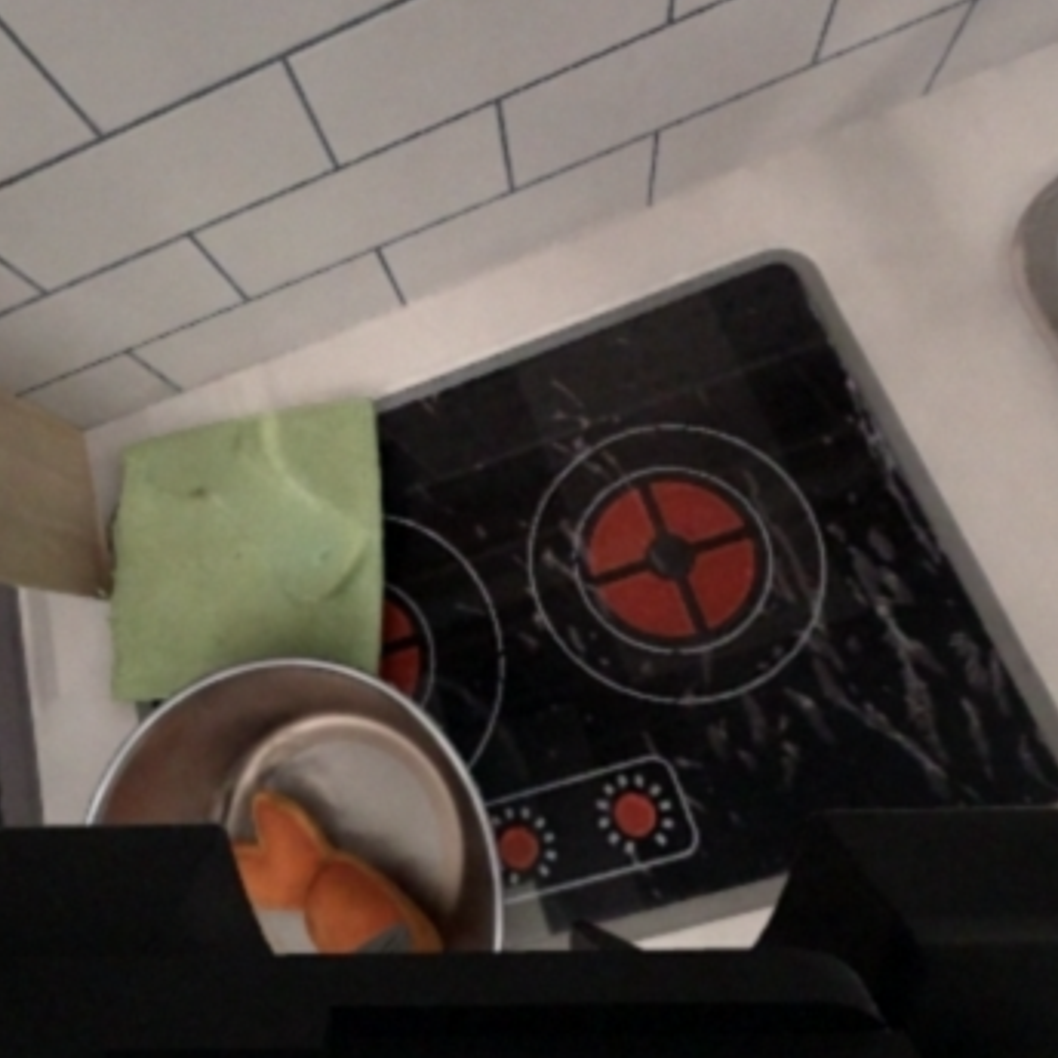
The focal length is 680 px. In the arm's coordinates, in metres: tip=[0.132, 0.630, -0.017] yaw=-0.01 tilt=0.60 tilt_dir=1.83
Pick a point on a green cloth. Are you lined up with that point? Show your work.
Green cloth: at (284, 527)
Where the gripper would land if it went straight down: (503, 909)
Gap right in the picture: about -0.080 m
Gap up in the picture: about 0.110 m
Picture right, in the arm's axes = (cos(yaw), sin(yaw)) = (cos(-0.01), sin(-0.01)) = (1.000, -0.010)
Picture up, in the arm's axes = (-sin(yaw), cos(yaw)) = (0.010, 1.000)
Move = gap right * picture right + gap up * picture up = -0.080 * (1.000, -0.010) + 0.110 * (0.010, 1.000) = (-0.079, 0.111) m
Target = tip + move = (0.132, 0.630) + (-0.079, 0.111) = (0.053, 0.741) m
Distance to move = sqrt((-0.079)^2 + 0.111^2) = 0.136 m
Lined up (within 0.02 m)? 0.136 >= 0.02, so no
